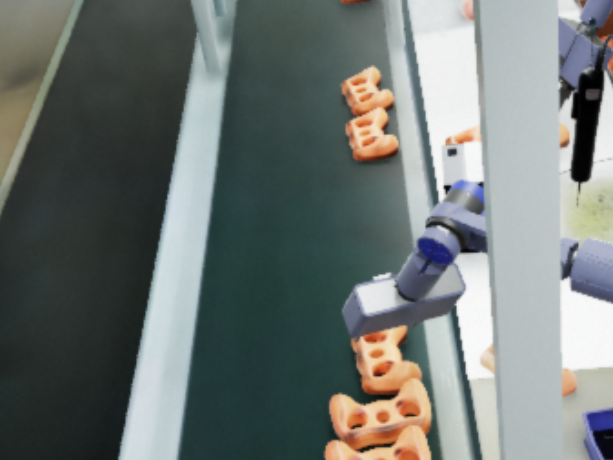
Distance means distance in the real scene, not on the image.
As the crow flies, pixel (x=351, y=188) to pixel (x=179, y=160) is 39 cm.
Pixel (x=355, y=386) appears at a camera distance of 167 cm.
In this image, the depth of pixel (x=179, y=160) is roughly 226 cm.
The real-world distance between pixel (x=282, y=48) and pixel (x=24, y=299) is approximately 98 cm.
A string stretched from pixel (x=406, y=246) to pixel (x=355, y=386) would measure 35 cm.
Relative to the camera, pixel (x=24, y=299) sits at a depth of 197 cm.
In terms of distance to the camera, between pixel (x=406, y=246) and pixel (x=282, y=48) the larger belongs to pixel (x=282, y=48).
